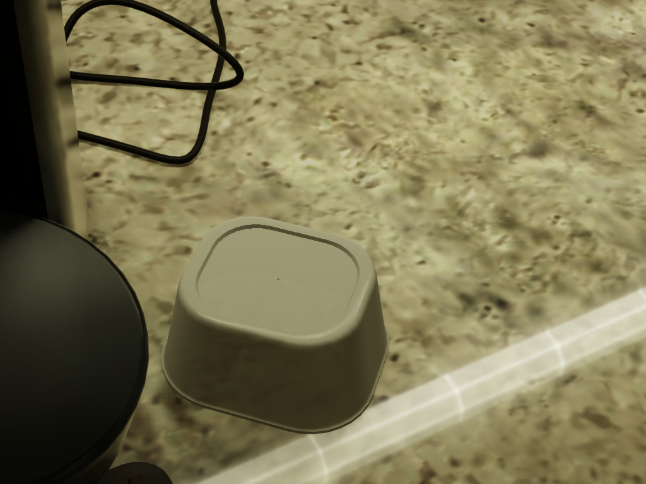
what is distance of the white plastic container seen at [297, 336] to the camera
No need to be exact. 0.45 m
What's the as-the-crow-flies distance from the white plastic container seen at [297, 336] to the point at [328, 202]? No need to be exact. 0.13 m
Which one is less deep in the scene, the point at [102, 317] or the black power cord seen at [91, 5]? The point at [102, 317]
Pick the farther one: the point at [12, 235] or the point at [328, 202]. The point at [328, 202]
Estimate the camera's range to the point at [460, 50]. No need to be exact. 0.66 m
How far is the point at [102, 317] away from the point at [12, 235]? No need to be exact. 0.05 m
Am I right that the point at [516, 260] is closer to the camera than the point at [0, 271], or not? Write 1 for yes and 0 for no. 0
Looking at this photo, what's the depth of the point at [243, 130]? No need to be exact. 0.60 m
